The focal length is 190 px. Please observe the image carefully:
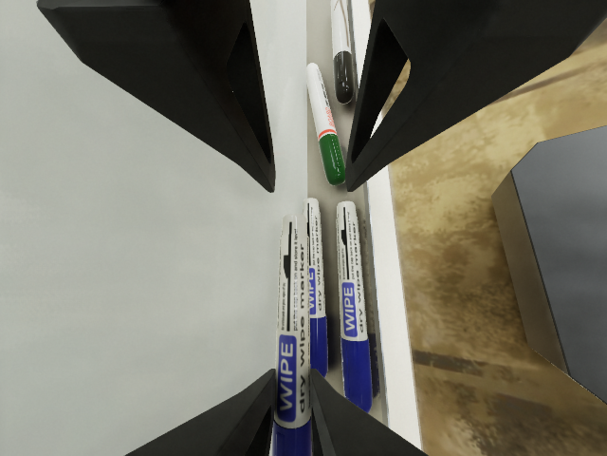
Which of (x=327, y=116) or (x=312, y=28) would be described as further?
(x=312, y=28)

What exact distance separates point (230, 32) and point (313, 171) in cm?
14.6

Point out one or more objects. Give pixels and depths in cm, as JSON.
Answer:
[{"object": "marker", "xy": [293, 260], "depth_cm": 9.9}]

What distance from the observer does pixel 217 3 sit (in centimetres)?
4.3

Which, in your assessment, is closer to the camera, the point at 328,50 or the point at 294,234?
the point at 294,234

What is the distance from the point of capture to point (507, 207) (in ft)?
1.859

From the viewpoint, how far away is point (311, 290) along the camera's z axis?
5.81 inches

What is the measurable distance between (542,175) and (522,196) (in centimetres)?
6.4

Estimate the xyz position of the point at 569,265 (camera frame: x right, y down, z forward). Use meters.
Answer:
(0.600, 0.085, 0.431)

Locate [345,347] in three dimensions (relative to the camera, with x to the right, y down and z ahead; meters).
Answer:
(0.028, 0.078, 0.125)

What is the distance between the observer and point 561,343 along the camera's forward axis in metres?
0.416

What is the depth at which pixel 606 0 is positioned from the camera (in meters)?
0.026

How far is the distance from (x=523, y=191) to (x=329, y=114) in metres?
0.631

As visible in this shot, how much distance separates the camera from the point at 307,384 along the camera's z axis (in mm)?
90

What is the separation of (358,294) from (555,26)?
127 millimetres

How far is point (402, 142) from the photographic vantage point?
56 millimetres

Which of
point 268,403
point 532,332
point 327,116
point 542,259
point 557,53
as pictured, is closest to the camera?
point 557,53

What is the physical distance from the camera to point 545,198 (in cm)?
47.1
